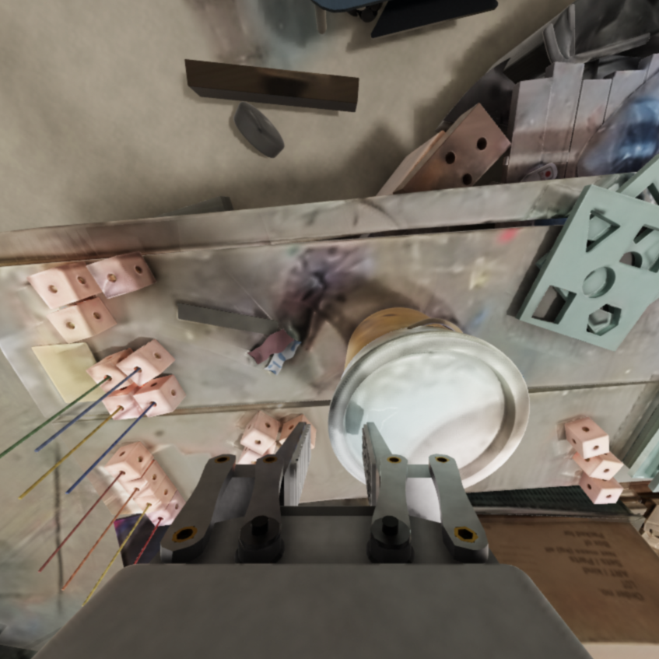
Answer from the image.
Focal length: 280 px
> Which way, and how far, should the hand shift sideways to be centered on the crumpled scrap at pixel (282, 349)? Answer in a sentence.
The sideways correction needed to align the end effector with the crumpled scrap at pixel (282, 349) is 0.058 m to the left.
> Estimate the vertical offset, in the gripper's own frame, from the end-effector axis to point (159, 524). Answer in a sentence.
The TCP, moving up or down in the tool frame to center on point (159, 524), needs to go 0.180 m down.
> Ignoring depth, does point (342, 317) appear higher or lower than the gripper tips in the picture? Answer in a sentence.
Point (342, 317) is higher in the picture.
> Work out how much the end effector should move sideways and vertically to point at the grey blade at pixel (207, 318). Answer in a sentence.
In the plane normal to the approach direction, the tool must move to align with the grey blade at pixel (207, 318) by 0.132 m to the left and 0.082 m up.
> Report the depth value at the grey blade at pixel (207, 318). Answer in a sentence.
From where the picture was taken, the grey blade at pixel (207, 318) is about 0.281 m away.
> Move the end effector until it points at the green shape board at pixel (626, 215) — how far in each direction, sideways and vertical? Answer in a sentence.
For a straight-on approach to the green shape board at pixel (626, 215), shift the end effector 0.242 m to the right and 0.167 m up.
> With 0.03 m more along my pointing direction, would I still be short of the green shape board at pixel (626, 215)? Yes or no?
Yes
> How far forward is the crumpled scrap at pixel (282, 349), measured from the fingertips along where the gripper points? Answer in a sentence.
In the gripper's forward direction, the gap from the tips to the crumpled scrap at pixel (282, 349) measures 0.110 m.
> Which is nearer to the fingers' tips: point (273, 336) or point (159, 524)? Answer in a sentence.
The jaws are nearer to one of point (273, 336) and point (159, 524), namely point (273, 336).
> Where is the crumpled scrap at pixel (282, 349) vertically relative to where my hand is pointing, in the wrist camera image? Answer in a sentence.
In the wrist view, the vertical jog that puts the tool tip in line with the crumpled scrap at pixel (282, 349) is 0.050 m up.
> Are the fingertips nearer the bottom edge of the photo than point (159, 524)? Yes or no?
No.
